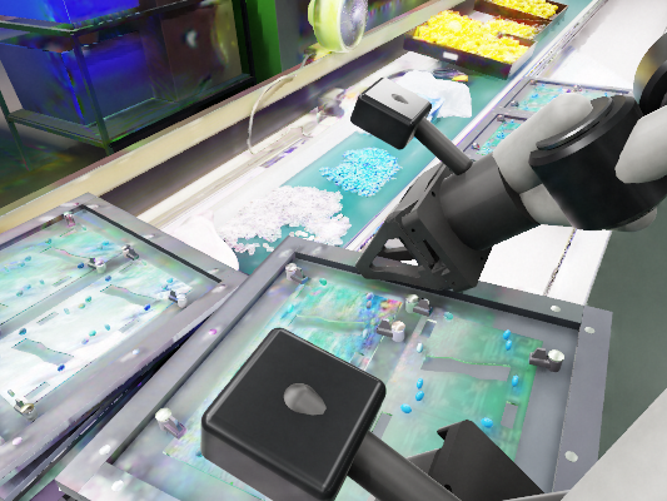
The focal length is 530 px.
How far is the surface at (204,431) to the circuit board tray at (66,315)?
39.9 centimetres
Roughly how far is the surface at (104,268) from the surface at (666,168) in the actual scene?
Close to 48.1 centimetres.
Estimate how far the surface at (178,307) lies from the surface at (453,125) in the physical scene.
I get 80.8 centimetres.
Kindly provide the distance between the surface at (33,410) and the surface at (449,152).
Straight line: 35.6 centimetres.
How far from the camera would you say the circuit board tray at (66,315) is?
Somewhere near 48.1 centimetres.
Of the surface at (104,268) and the surface at (666,168), which lies nearer to the camera?
The surface at (666,168).
